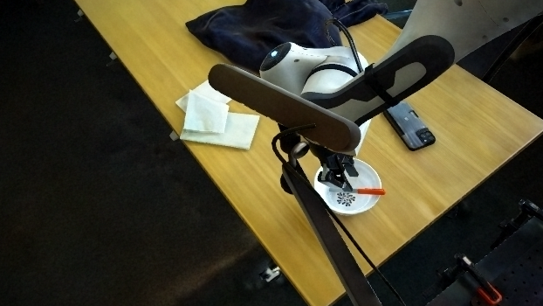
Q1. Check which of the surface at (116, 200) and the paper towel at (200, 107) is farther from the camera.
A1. surface at (116, 200)

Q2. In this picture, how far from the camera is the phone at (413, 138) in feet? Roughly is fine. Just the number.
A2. 3

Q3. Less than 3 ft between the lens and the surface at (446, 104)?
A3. no

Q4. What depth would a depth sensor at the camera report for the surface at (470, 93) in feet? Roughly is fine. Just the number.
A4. 4

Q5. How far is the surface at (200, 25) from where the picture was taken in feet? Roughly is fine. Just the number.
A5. 5

